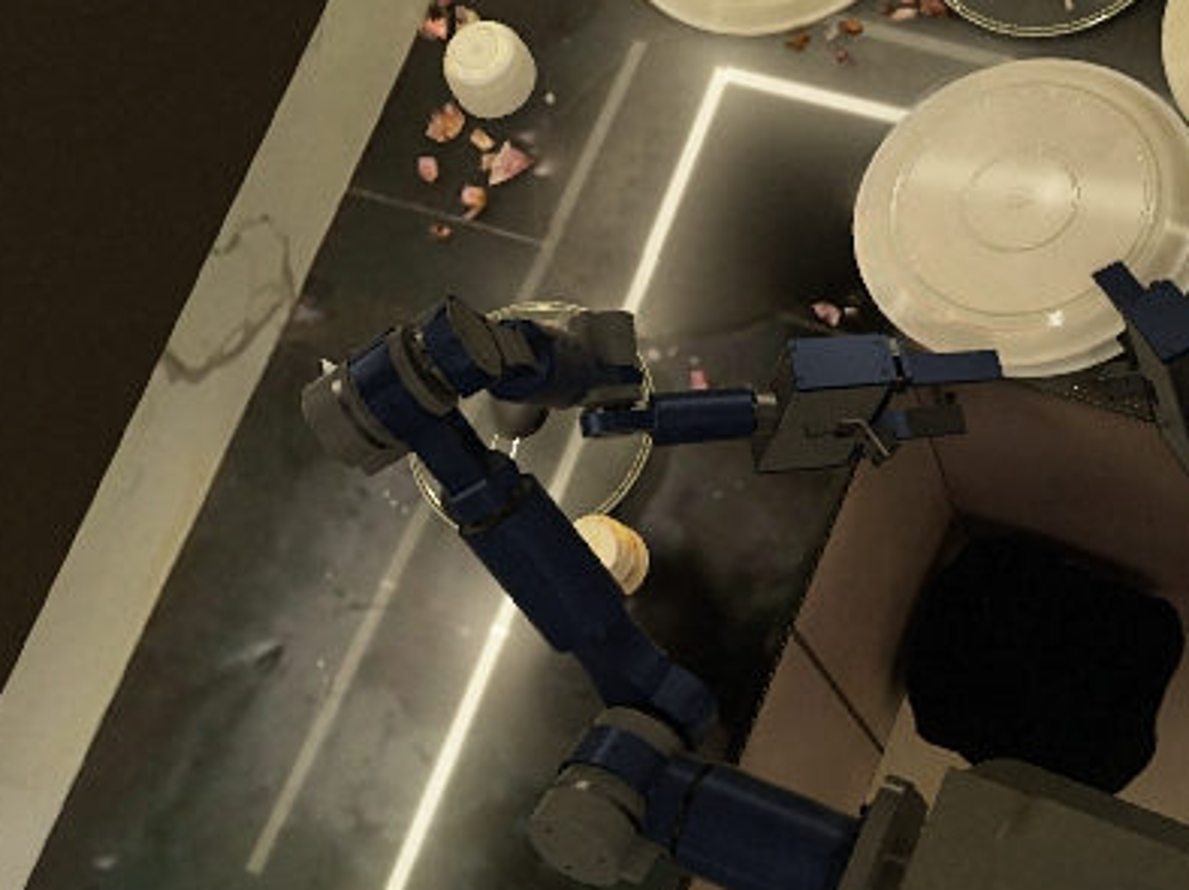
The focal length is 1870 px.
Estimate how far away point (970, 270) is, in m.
1.62
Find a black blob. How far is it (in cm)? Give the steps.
Position in the image: (1045, 674)
Edges: (920, 630), (1162, 702)
Apparent span = √((1162 − 920)² + (702 − 630)²) = 252 px
Physical span ≈ 29.4 cm
Depth = focal length × physical span ÷ apparent span = 1870 × 29.4 ÷ 252 = 218.2 cm
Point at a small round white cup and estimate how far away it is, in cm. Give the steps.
Position in the image: (475, 67)
Edges: (449, 43), (527, 95)
Apparent span = √((527 − 449)² + (95 − 43)²) = 94 px
Physical span ≈ 8.7 cm
Depth = focal length × physical span ÷ apparent span = 1870 × 8.7 ÷ 94 = 173.1 cm
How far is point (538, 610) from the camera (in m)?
1.29
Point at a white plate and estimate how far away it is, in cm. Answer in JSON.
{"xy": [988, 209], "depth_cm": 163.3}
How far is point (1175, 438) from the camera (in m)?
1.49
